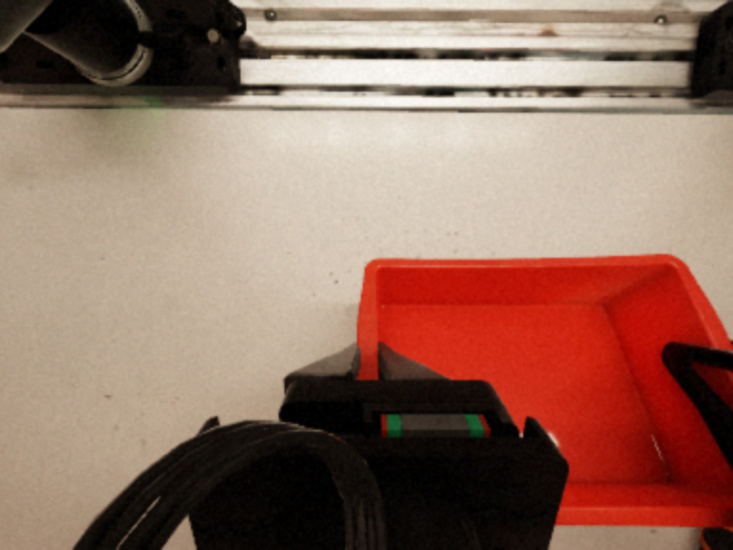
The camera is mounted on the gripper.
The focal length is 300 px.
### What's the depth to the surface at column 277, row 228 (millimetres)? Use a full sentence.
From the viewpoint of this photo, the surface at column 277, row 228 is 286 mm away.

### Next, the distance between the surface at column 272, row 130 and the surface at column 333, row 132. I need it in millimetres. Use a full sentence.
The actual distance between the surface at column 272, row 130 and the surface at column 333, row 132 is close to 57 mm.

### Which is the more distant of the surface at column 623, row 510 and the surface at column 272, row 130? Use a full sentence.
Depth comparison of the surface at column 623, row 510 and the surface at column 272, row 130: the farther is the surface at column 272, row 130.

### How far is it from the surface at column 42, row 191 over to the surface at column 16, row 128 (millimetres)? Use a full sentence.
The real-world distance between the surface at column 42, row 191 and the surface at column 16, row 128 is approximately 59 mm.

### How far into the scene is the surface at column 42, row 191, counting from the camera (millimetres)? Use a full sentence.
The range from the camera to the surface at column 42, row 191 is 279 mm.

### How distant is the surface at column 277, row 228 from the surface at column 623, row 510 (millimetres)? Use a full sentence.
The real-world distance between the surface at column 623, row 510 and the surface at column 277, row 228 is approximately 291 mm.

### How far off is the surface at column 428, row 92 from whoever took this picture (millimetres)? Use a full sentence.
The surface at column 428, row 92 appears at a camera distance of 282 mm.

